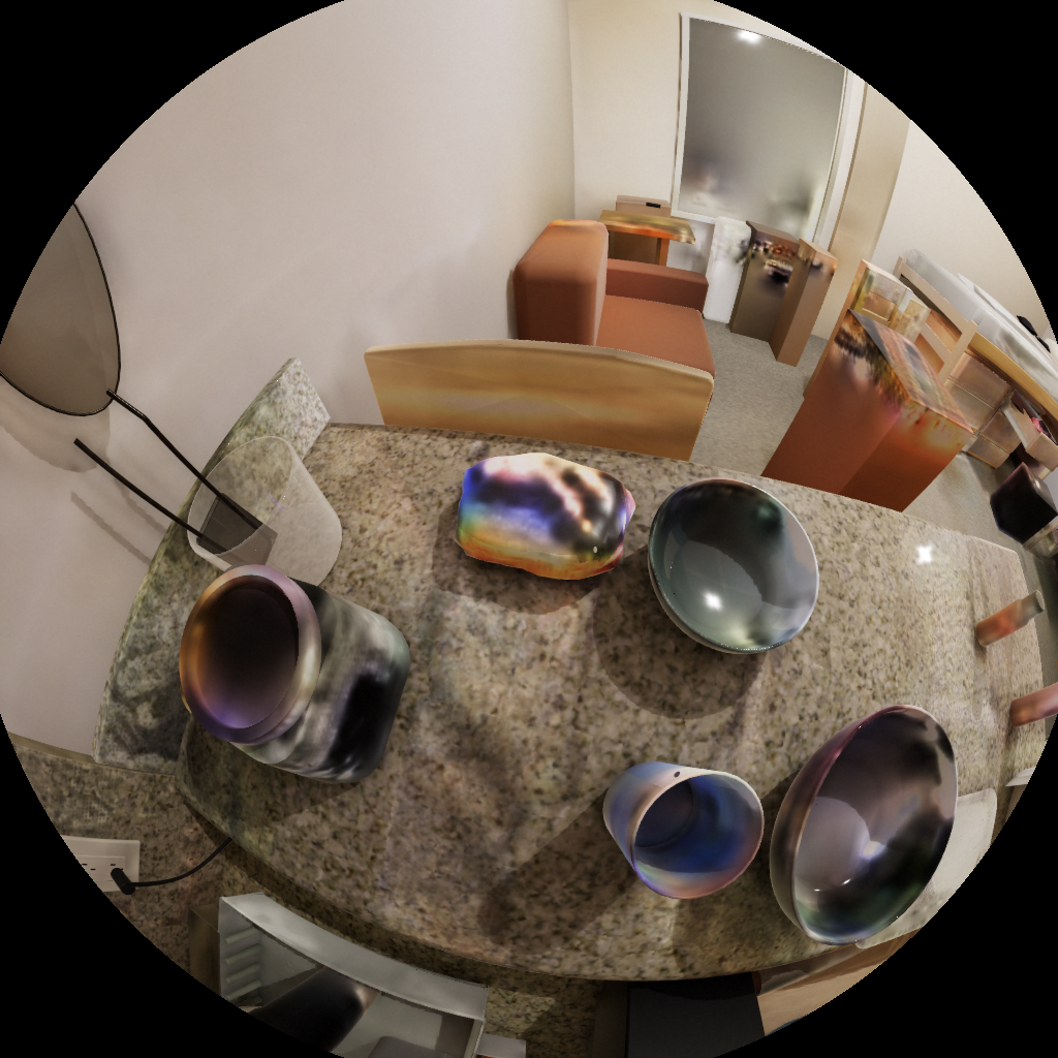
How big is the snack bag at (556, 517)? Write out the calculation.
Physical size ≈ 14.2 cm
Endpoints: (463, 493), (623, 536)
Apparent size = √((623 - 463)² + (536 - 493)²) = 166 px
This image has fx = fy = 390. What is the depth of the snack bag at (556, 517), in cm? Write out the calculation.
Distance from the camera = focal length × physical size / apparent size = 390 × 14.2 / 166 = 33.4 cm
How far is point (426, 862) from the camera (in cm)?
21.1
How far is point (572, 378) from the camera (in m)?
0.390
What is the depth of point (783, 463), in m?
1.184
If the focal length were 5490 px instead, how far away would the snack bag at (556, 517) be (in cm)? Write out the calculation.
Distance from the camera = focal length × physical size / apparent size = 5490 × 14.2 / 166 = 469.6 cm
